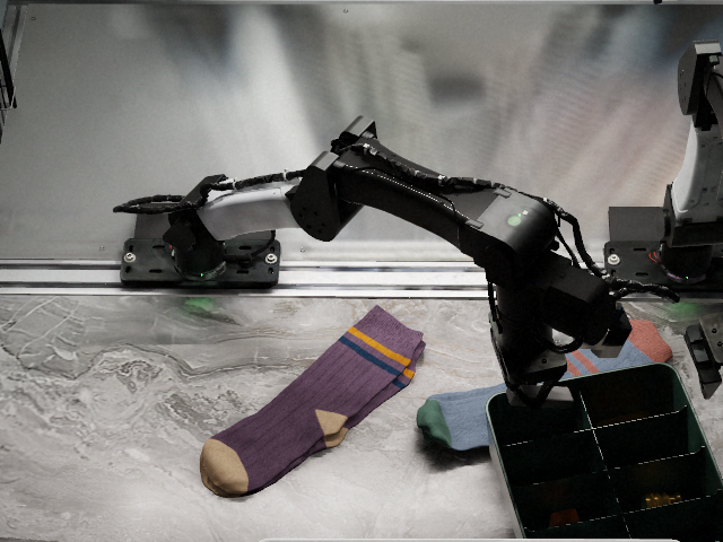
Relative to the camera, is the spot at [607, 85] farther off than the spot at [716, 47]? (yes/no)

yes

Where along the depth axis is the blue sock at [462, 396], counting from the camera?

7.9 feet

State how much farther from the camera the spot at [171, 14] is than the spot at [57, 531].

1.8 feet

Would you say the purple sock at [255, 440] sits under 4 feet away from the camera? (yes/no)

no

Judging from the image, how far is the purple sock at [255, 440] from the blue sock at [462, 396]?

0.8 feet

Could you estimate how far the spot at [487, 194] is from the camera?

6.9 feet

